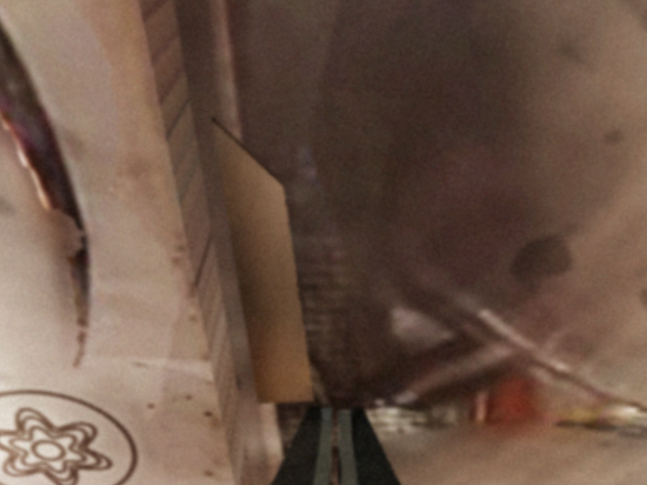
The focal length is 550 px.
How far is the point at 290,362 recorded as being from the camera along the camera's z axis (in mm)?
110

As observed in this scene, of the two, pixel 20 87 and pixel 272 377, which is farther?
pixel 272 377

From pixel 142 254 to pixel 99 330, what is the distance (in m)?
0.018

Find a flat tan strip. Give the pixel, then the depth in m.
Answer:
[269,262], 0.095 m

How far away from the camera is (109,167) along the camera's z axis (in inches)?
2.78

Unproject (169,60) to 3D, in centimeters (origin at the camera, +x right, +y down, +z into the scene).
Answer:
(-2.0, -2.3, 6.9)

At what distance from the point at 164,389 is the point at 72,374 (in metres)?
0.015

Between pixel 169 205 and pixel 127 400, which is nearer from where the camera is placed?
pixel 169 205

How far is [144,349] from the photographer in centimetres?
9.1

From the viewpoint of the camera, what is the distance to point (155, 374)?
9.4 cm

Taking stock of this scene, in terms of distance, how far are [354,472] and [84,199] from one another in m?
0.060

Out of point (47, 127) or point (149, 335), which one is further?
point (149, 335)

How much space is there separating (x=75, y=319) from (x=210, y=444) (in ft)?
0.122

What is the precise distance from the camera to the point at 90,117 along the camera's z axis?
2.62 inches

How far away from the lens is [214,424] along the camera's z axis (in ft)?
0.336

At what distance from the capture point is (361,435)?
10.6 cm

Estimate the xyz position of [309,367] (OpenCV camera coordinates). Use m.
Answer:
(-0.003, 0.025, 0.111)

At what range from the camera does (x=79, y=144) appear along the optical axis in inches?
2.70
